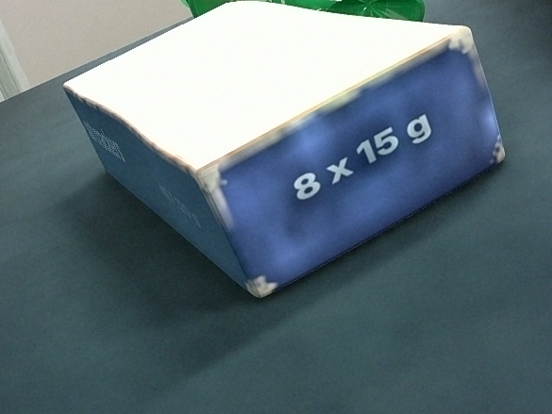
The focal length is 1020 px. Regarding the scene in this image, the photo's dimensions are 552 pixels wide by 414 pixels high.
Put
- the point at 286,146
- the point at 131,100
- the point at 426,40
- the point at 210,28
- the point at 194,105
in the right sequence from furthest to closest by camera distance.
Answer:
the point at 210,28 > the point at 131,100 > the point at 194,105 > the point at 426,40 > the point at 286,146

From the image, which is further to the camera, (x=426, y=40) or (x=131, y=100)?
(x=131, y=100)

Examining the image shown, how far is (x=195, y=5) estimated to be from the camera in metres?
0.563

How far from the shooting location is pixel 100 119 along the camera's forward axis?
1.355ft

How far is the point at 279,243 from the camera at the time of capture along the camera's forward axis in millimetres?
301

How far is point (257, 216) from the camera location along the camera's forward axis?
0.296m

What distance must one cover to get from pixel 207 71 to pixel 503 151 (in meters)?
0.120

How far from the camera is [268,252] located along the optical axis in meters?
0.300

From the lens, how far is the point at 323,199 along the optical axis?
303mm

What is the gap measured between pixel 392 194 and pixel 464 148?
0.029 m

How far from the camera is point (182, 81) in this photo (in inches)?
15.15

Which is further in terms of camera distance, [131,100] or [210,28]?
[210,28]

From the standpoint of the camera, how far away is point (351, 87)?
302 mm

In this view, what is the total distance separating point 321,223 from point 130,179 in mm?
136

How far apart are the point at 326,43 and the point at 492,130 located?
70 millimetres

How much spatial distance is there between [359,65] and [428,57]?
0.075ft

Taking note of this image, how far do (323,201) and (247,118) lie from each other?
3.6 cm

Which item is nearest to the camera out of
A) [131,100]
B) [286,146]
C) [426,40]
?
[286,146]

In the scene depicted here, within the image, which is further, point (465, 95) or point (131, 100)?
point (131, 100)

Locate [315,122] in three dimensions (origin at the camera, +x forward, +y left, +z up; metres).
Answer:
(0.298, -0.012, 0.025)

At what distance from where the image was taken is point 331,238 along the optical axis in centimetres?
30.7

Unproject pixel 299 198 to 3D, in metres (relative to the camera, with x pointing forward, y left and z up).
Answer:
(0.300, -0.007, 0.003)

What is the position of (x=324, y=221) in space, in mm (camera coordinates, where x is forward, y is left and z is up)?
(305, -14, -4)
